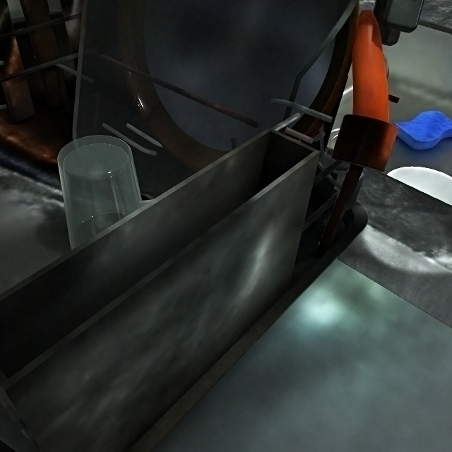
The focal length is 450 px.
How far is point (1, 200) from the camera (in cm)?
42.2
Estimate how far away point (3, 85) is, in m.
0.484
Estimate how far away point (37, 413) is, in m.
0.170
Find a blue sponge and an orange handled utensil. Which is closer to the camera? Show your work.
Blue sponge: pixel (425, 136), depth ≈ 80.0 cm
Orange handled utensil: pixel (369, 66), depth ≈ 29.7 cm
Comparison: 29.7 < 80.0
Closer: orange handled utensil
